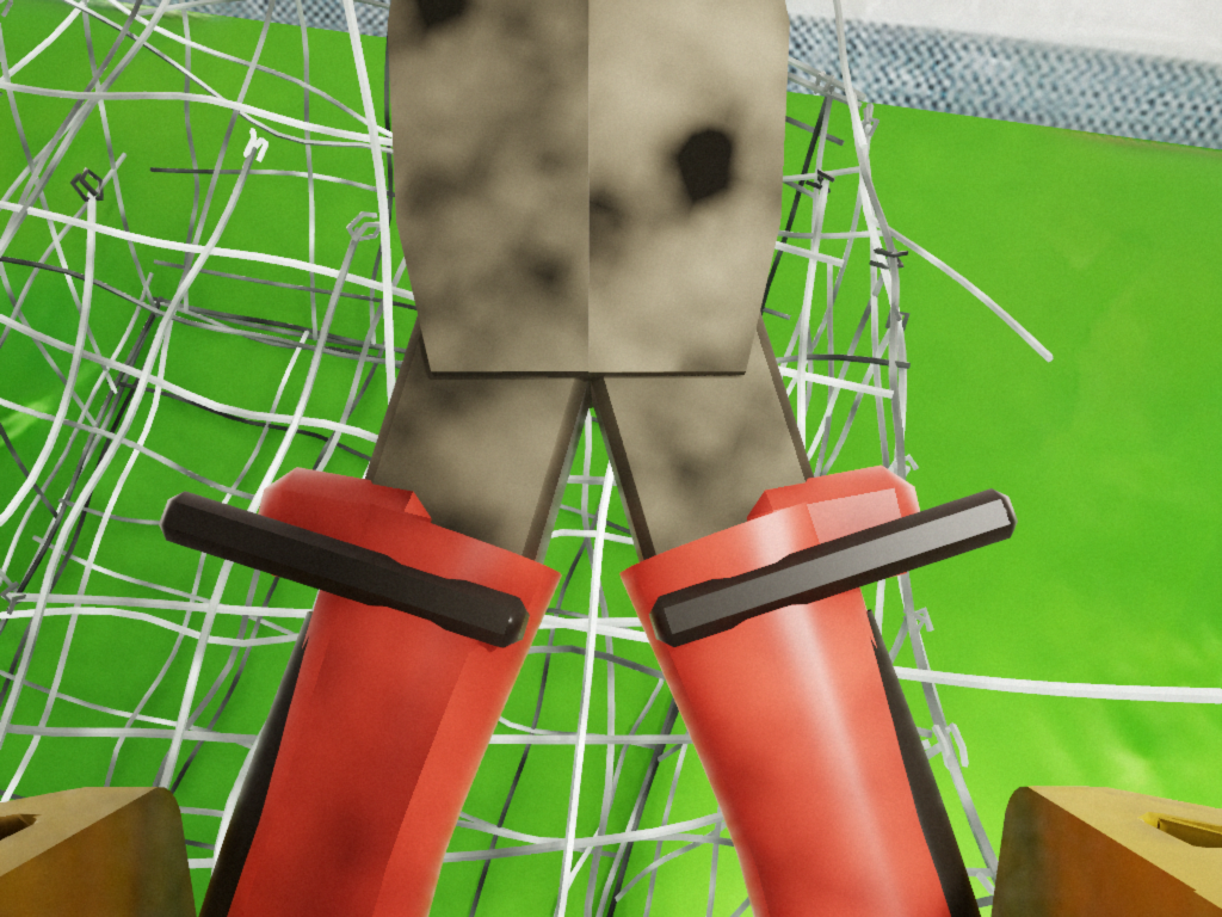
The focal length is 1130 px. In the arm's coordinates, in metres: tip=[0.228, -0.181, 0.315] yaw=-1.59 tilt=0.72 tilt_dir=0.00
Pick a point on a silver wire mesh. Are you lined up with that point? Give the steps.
Silver wire mesh: at (7, 714)
Spot straight below the gripper: (624, 900)
Offset right in the image ≈ -0.122 m
Offset up in the image ≈ 0.035 m
Image right, in the arm's axes = (cos(yaw), sin(yaw)) = (cos(-1.59), sin(-1.59)) = (-0.019, -1.000)
Image up, in the arm's axes = (-sin(yaw), cos(yaw)) = (1.000, -0.019)
Move = offset right × image right + offset up × image up = -0.122 × (-0.019, -1.000) + 0.035 × (1.000, -0.019) = (0.037, 0.121) m
Goal = tip + move = (0.228, -0.181) + (0.037, 0.121) = (0.265, -0.060) m
Distance to move = √(0.037² + 0.121²) = 0.127 m
Lined up (within 0.02 m)? 0.127 ≥ 0.02, so no
